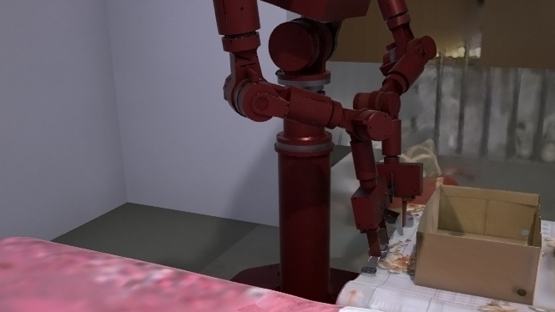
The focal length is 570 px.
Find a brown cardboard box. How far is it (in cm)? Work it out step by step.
Pixel: (479, 260)
Opposite edges: (416, 231), (541, 250)
Size in pixels = √((541 - 416)² + (250 - 231)²) = 126 px
True size ≈ 22.6 cm
Distance = focal length × true size / size in pixels = 570 × 22.6 / 126 = 102.2 cm
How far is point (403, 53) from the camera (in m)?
1.552
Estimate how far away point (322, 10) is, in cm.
112.5
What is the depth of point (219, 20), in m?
0.952
